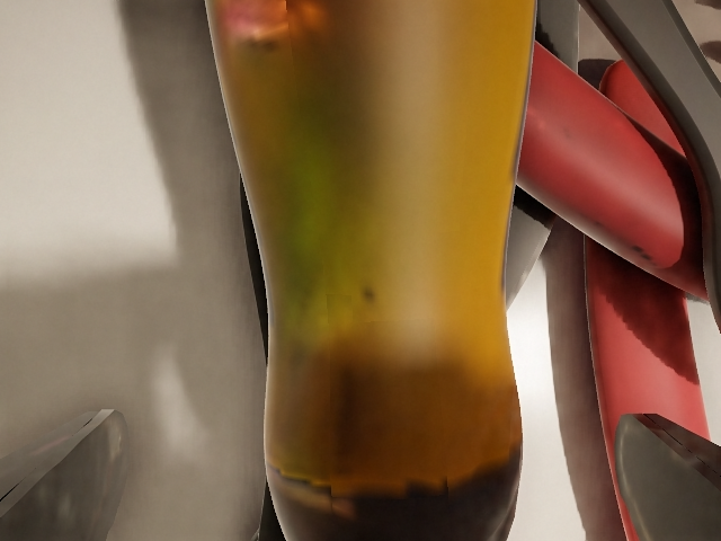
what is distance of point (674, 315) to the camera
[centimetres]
9.1cm
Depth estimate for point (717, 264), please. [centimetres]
7.5cm
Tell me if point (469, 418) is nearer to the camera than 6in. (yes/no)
Yes
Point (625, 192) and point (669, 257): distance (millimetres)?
9mm
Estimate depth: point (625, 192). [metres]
0.078m
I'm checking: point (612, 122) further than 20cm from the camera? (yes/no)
No
